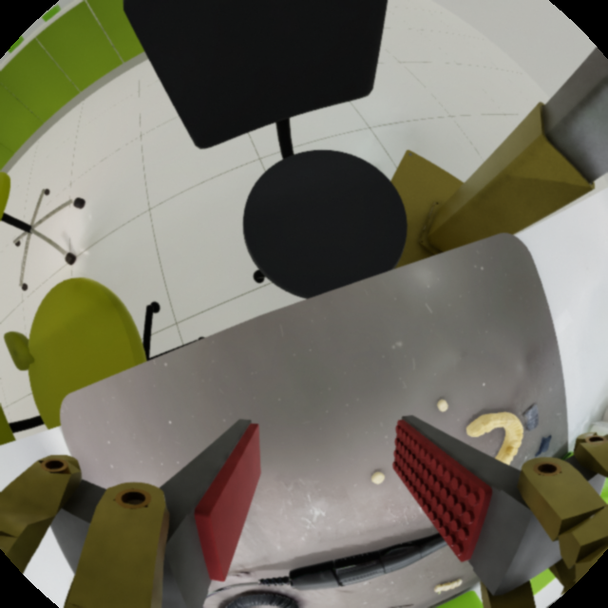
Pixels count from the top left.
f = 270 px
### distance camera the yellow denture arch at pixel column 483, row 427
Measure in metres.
0.164 m

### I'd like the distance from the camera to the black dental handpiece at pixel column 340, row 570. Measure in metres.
0.142 m

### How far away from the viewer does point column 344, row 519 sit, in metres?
0.169 m

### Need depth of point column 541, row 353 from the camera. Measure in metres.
0.182 m

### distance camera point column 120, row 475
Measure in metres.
0.174 m

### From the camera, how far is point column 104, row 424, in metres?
0.180 m

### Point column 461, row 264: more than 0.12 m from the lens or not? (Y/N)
Y

